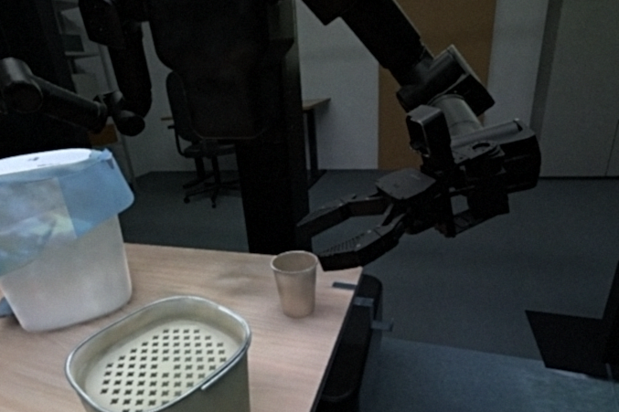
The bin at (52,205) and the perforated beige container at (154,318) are 23.7 centimetres apart.
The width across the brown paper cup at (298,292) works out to 5.6 centimetres.
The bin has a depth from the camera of 51.8 centimetres.
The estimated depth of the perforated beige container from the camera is 41.4 centimetres.
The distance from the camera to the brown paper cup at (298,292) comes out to 55.1 centimetres.
